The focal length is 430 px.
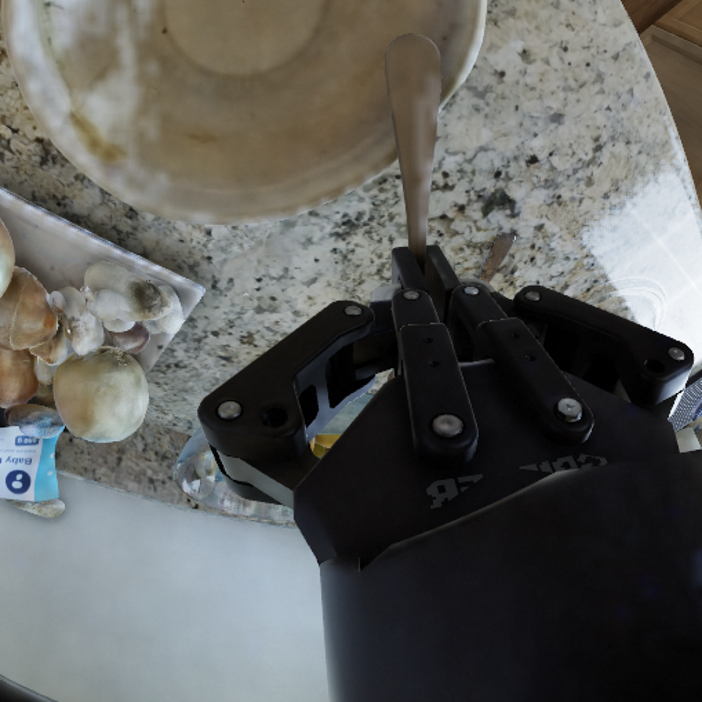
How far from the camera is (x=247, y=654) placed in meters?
0.443

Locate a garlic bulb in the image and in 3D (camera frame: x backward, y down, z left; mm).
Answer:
[113,295], at (-266, -33, 167)

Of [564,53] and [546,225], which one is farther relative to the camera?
[546,225]

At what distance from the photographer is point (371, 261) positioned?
0.327m

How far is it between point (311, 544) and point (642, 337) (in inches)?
3.86

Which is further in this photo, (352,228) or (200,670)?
(200,670)

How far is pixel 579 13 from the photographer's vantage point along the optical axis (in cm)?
17.3

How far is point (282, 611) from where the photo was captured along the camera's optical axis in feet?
1.684

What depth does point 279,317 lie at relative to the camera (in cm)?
37.0

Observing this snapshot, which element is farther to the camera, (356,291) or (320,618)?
(320,618)

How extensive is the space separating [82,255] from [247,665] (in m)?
0.503

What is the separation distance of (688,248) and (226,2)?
0.481 metres

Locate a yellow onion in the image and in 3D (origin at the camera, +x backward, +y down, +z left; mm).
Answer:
(117, 395), at (-314, 42, 190)

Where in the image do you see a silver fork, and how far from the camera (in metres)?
(415, 141), 0.134 metres

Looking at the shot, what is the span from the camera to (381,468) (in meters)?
0.078

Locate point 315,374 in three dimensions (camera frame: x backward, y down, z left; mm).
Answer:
(-107, 6, 9)

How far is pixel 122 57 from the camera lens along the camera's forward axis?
15.5 centimetres

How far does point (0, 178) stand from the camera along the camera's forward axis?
0.221 meters

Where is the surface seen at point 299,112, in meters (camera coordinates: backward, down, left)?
(-0.192, -0.121, 0.027)

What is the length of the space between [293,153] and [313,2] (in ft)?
0.259
